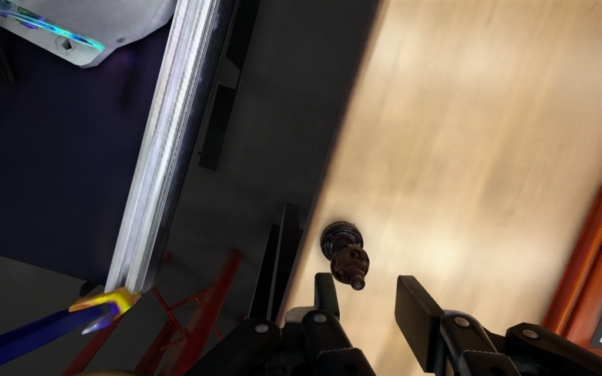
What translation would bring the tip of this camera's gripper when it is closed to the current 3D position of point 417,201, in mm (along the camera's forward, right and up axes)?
(77, 49, 38)

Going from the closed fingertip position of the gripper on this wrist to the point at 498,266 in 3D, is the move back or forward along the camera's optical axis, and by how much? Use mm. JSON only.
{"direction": "forward", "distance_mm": 86}

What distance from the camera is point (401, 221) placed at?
24.0cm

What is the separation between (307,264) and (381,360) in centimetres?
9.0

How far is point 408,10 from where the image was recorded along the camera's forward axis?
0.714 ft

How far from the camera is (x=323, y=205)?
23.8 centimetres

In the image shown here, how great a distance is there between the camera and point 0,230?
329 millimetres

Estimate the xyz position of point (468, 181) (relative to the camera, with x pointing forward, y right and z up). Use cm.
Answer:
(23.6, 11.0, 0.4)

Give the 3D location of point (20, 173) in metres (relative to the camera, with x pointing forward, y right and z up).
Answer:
(0.321, -0.249, 0.013)

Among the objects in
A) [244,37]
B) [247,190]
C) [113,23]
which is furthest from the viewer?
[247,190]

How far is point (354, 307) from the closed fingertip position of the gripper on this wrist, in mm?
97

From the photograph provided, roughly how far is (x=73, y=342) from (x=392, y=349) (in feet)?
4.829

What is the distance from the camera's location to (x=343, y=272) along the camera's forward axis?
0.618ft

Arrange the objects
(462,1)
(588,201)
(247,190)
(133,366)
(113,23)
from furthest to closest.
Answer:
(133,366) > (247,190) > (113,23) > (588,201) > (462,1)

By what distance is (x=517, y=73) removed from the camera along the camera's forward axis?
0.737ft

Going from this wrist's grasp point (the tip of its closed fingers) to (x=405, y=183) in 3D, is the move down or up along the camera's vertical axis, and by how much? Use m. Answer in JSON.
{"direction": "up", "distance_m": 0.050}

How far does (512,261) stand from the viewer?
0.246m

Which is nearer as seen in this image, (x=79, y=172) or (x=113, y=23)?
(x=113, y=23)

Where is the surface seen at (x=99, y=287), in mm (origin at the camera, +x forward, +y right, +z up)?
(1291, -720, -356)

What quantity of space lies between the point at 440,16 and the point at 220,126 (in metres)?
1.008

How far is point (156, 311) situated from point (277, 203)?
0.596 meters

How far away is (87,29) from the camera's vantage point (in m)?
0.259

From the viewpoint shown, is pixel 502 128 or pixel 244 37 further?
pixel 244 37

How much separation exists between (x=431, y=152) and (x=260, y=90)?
1.017 metres

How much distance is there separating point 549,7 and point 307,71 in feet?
3.280

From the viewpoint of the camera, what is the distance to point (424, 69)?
0.223 metres

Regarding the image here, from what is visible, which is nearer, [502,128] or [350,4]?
[502,128]
